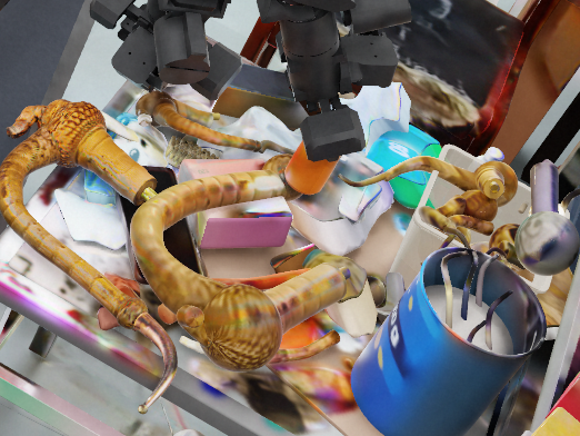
Check whether the distance from the camera to the small rectangular pack near (248, 230) is below 1 meter. -> no
Quick one: depth of the orange brown pipe near (72, 136)? (in metres) Leave out the unit. -> 1.69
is the large yellow brown pipe near (228, 338) closer than 3 meters to the camera -> yes
How far away does the spot at pixel (31, 157) sit from the point where this was shot? (in metres) Leave out the unit. -> 1.68
Figure out whether the small pipe near (490, 180) or the spot at pixel (547, 67) is nearer the camera. -> small pipe near (490, 180)
What distance is the spot at pixel (207, 321) from the camera at? (in metres) Leave out the unit. -> 1.57
